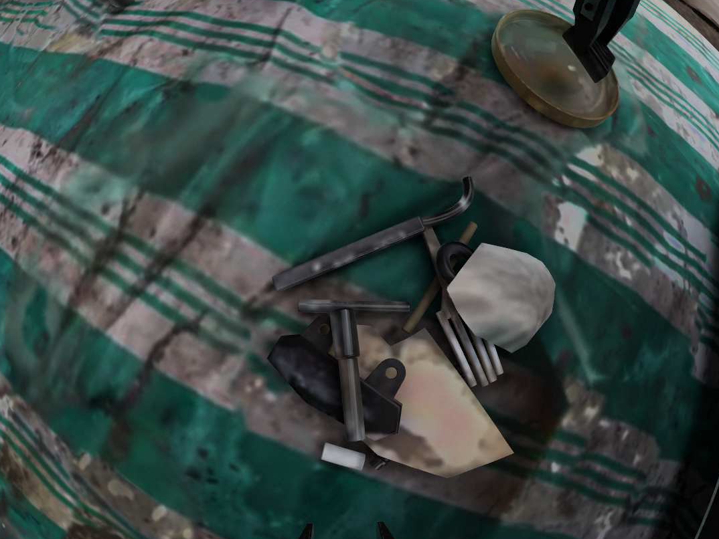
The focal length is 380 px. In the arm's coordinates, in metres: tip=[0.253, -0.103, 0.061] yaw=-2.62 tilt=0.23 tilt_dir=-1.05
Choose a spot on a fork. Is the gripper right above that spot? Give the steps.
Fork: pixel (432, 240)
Where the gripper would land: (342, 465)
Gap right in the image ~ 0.047 m
Gap up in the image ~ 0.118 m
Image right, in the arm's axes = (cos(yaw), sin(yaw)) = (cos(-2.62), sin(-2.62)) = (-0.867, -0.498)
Image up, in the arm's axes = (-sin(yaw), cos(yaw)) = (0.498, -0.867)
Move = gap right * image right + gap up * image up = 0.047 * (-0.867, -0.498) + 0.118 * (0.498, -0.867) = (0.018, -0.126) m
Target = tip + move = (0.253, -0.103) + (0.018, -0.126) = (0.271, -0.229) m
Length of the move = sqrt(0.018**2 + (-0.126)**2) = 0.127 m
Lined up (within 0.02 m)? 0.127 >= 0.02, so no
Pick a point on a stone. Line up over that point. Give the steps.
Stone: pixel (511, 317)
Where the gripper would land: (342, 465)
Gap right in the image ~ 0.083 m
Gap up in the image ~ 0.076 m
Image right, in the arm's axes = (cos(yaw), sin(yaw)) = (cos(-2.62), sin(-2.62)) = (-0.867, -0.498)
Image up, in the arm's axes = (-sin(yaw), cos(yaw)) = (0.498, -0.867)
Move = gap right * image right + gap up * image up = 0.083 * (-0.867, -0.498) + 0.076 * (0.498, -0.867) = (-0.034, -0.107) m
Target = tip + move = (0.253, -0.103) + (-0.034, -0.107) = (0.219, -0.210) m
Length of the move = sqrt((-0.034)**2 + (-0.107)**2) = 0.112 m
Lined up to begin with (within 0.02 m)? 0.112 >= 0.02, so no
